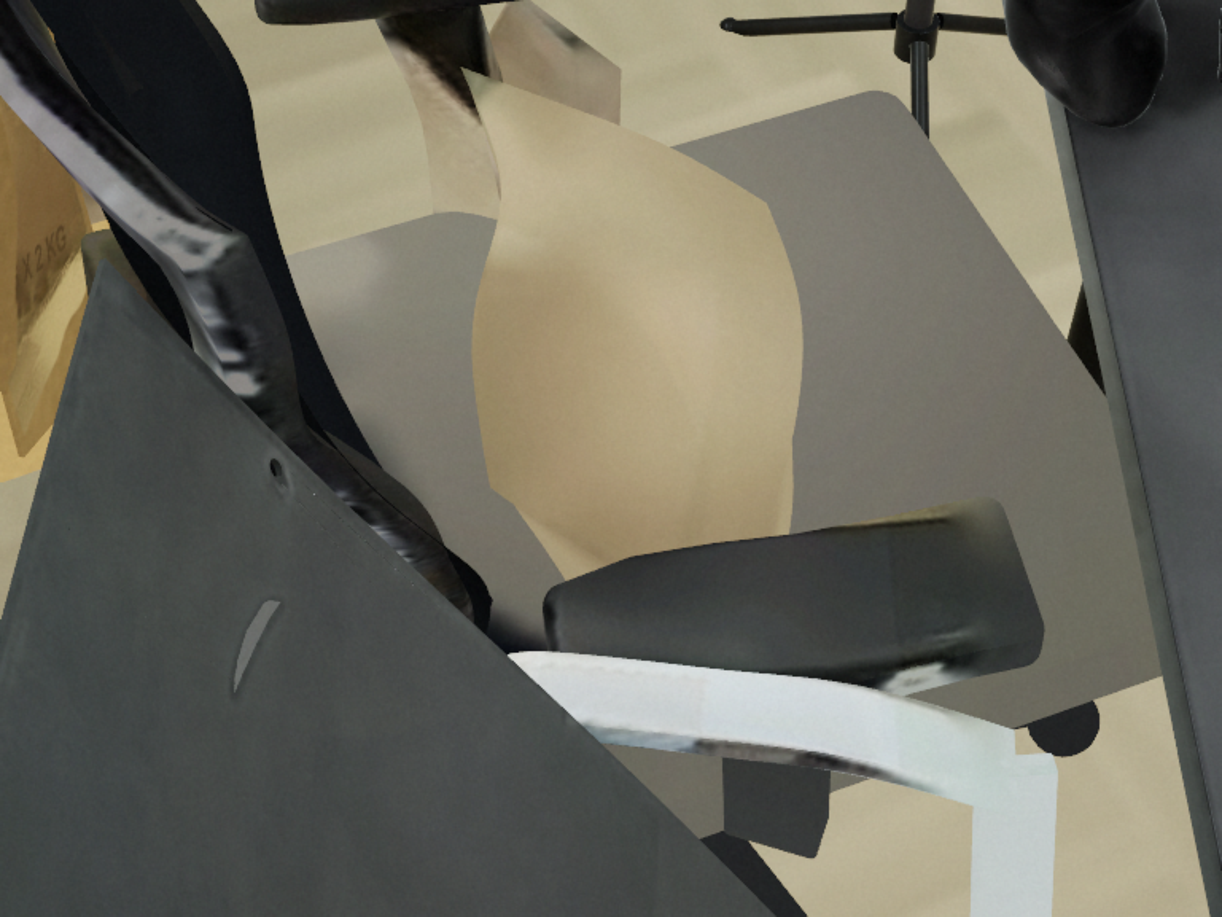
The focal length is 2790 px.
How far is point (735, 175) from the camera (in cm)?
181.3
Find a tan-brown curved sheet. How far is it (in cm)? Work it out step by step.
Pixel: (648, 327)
Edges: (477, 292), (795, 282)
Size in pixels = √((795 - 477)² + (292 - 282)²) = 318 px
Physical size ≈ 18.1 cm
Distance from the camera = focal length × physical size / size in pixels = 2790 × 18.1 / 318 = 158.8 cm
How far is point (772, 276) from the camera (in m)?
1.591
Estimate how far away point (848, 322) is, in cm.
173.3
